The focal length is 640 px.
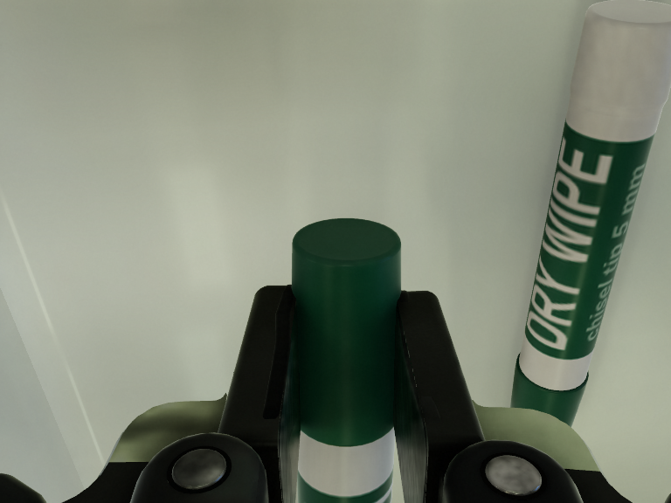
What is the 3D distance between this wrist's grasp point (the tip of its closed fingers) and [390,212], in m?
0.050

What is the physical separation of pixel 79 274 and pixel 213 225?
33 millimetres

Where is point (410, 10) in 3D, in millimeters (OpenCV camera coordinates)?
(14, -45, 120)

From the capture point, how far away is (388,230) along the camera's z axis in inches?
3.79

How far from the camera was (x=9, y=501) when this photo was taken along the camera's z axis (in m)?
0.055

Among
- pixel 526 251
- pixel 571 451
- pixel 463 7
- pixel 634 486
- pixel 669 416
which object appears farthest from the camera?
pixel 634 486

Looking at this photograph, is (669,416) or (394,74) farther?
(669,416)

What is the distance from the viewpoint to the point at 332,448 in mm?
101

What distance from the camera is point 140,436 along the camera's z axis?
2.79 inches

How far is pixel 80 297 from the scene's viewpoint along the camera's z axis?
0.485ft

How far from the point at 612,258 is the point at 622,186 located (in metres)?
0.019

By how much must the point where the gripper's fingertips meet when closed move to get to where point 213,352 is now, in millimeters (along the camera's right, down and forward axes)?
(-33, 11, 60)

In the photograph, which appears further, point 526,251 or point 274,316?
point 526,251

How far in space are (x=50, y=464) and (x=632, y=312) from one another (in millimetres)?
162

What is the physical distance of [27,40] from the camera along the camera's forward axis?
0.374 ft

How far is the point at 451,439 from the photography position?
0.067 m

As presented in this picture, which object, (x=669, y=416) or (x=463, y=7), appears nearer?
(x=463, y=7)

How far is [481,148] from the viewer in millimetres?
139

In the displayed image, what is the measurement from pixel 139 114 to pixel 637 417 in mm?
175

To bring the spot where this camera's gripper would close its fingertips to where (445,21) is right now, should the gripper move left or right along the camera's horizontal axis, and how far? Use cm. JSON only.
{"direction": "right", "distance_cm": 1.9}

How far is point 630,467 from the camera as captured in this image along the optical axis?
21.9 centimetres

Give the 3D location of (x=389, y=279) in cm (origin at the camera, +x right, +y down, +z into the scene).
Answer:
(0.8, 0.4, 9.1)

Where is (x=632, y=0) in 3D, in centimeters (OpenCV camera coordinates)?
(5.7, -4.8, 12.1)

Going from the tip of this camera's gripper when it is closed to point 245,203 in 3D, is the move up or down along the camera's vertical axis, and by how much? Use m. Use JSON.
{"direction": "up", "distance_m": 0.025}

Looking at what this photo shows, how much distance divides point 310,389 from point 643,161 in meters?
0.081

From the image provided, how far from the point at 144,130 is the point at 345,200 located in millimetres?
45

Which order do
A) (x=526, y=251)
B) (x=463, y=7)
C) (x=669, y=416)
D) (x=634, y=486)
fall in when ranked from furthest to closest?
(x=634, y=486) → (x=669, y=416) → (x=526, y=251) → (x=463, y=7)
